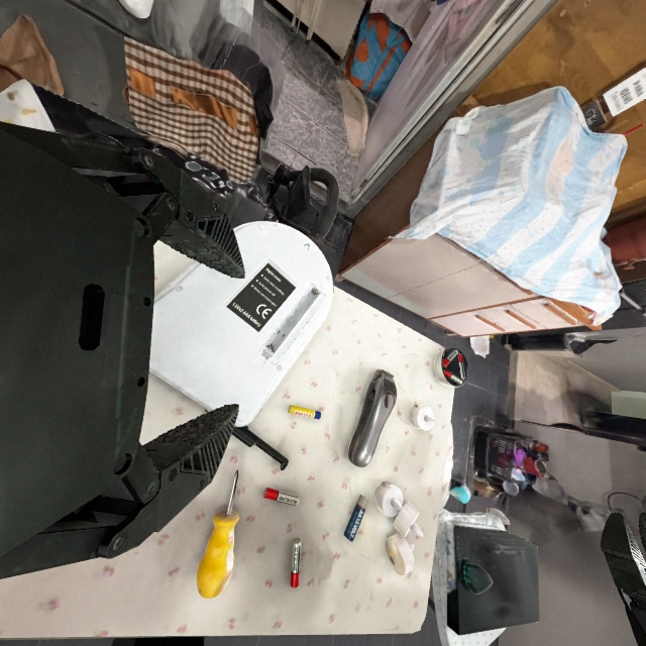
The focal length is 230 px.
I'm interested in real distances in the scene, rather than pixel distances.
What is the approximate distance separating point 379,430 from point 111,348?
0.315 m

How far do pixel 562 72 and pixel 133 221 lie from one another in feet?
4.653

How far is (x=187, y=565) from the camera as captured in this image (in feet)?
0.757

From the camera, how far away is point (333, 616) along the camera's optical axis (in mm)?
280

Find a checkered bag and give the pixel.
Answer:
[218, 124]

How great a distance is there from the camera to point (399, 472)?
0.348 metres

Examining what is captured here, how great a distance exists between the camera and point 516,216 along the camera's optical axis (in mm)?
838

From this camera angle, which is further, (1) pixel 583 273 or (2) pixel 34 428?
(1) pixel 583 273

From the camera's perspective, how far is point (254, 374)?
25.1 cm

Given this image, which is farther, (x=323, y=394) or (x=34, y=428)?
(x=323, y=394)

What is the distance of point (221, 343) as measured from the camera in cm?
24.2

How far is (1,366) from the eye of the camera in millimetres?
43

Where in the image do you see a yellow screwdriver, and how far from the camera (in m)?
[210, 580], 0.211 m

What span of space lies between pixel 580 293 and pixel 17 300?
1614mm

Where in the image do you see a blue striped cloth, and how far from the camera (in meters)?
(504, 174), 0.811 meters

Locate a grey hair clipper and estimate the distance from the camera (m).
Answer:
(384,397), 0.317 m

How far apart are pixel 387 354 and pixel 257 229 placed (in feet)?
0.858

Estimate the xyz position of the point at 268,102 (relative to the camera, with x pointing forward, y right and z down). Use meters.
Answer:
(0.947, -0.221, -0.904)

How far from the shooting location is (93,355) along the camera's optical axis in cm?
5.7

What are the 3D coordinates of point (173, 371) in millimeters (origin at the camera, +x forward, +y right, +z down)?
(221, -143, 47)

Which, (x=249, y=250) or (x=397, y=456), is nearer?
(x=249, y=250)
